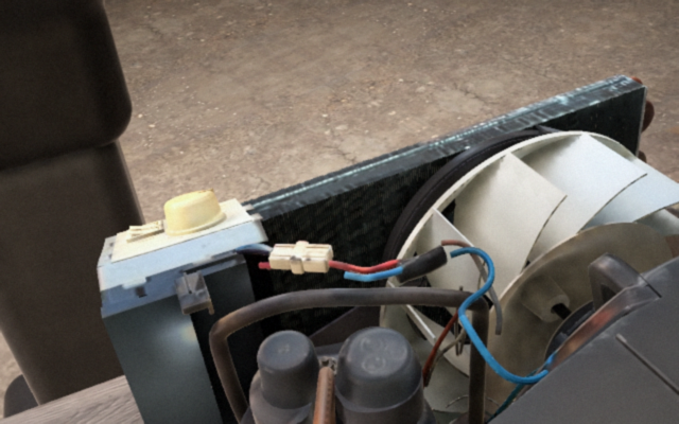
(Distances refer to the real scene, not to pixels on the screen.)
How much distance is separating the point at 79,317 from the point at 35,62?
11.74 inches

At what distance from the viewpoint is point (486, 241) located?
17.91 inches

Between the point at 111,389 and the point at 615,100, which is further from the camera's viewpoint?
the point at 111,389

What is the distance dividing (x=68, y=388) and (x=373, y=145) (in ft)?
4.802

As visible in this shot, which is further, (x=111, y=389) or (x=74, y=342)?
(x=74, y=342)

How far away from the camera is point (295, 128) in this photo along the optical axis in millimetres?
2338

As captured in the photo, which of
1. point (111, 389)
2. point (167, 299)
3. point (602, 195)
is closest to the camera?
point (167, 299)

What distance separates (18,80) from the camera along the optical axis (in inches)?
25.96

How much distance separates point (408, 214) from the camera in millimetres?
490

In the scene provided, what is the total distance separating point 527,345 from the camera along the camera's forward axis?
515 mm

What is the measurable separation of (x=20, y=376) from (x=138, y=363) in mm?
1055

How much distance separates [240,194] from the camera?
2092 mm

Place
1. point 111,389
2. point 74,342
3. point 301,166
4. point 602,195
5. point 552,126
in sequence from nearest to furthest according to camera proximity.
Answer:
1. point 602,195
2. point 552,126
3. point 111,389
4. point 74,342
5. point 301,166

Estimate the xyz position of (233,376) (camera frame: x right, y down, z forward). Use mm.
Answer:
(-53, 84, 385)

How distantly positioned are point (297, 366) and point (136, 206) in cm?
52.0

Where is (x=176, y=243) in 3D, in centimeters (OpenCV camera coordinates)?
(-8.4, 1.6, 39.0)

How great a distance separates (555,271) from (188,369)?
0.830 feet

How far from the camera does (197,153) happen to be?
89.82 inches

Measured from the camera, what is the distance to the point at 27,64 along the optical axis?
654 mm

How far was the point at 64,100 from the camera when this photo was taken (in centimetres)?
68.5

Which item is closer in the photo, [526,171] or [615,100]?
[526,171]

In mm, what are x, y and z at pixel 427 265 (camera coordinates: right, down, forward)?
(42, 26, 368)

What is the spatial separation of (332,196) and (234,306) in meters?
0.120
